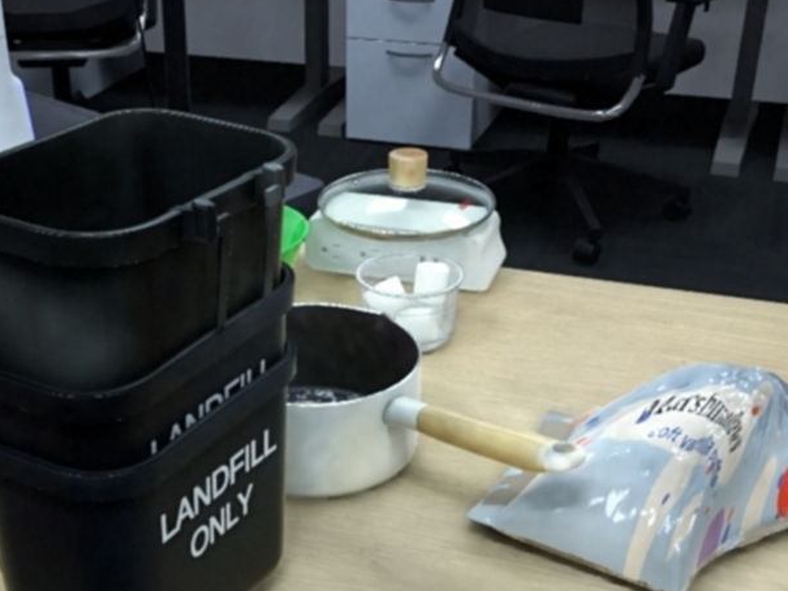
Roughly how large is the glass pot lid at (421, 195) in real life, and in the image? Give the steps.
Real size: about 16.7 cm
Edges: (319, 195), (493, 195)
Size in pixels = 493 - 319 = 174 px
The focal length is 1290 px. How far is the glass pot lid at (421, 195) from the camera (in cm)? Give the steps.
Distance = focal length * real size / size in pixels = 1290 * 16.7 / 174 = 123.8 cm
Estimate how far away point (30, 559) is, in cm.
70.3
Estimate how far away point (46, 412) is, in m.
0.625
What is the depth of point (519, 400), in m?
1.034
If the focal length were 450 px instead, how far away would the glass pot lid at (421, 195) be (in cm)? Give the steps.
Distance = focal length * real size / size in pixels = 450 * 16.7 / 174 = 43.2 cm
